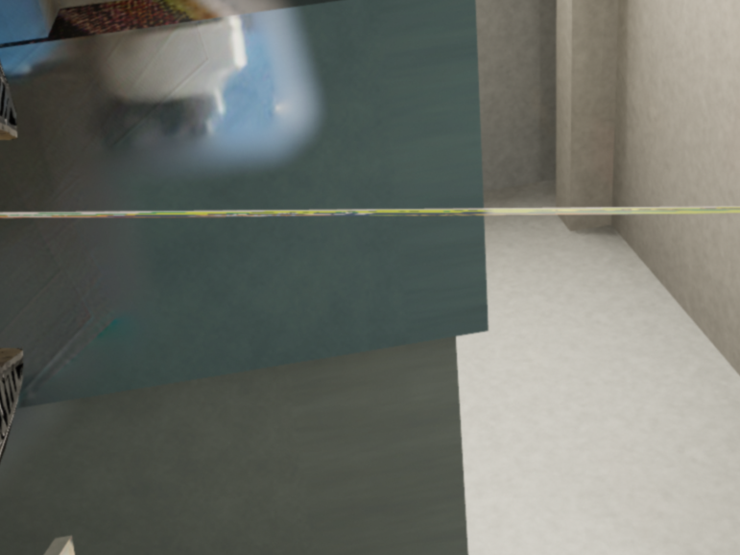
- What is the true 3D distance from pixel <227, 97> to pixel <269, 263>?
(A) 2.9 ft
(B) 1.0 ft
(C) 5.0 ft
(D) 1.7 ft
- B
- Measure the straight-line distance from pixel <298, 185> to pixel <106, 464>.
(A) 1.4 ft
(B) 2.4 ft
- B
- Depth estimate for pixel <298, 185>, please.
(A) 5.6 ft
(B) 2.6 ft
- A
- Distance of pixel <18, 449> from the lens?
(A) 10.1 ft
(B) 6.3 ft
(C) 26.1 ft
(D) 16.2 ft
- B
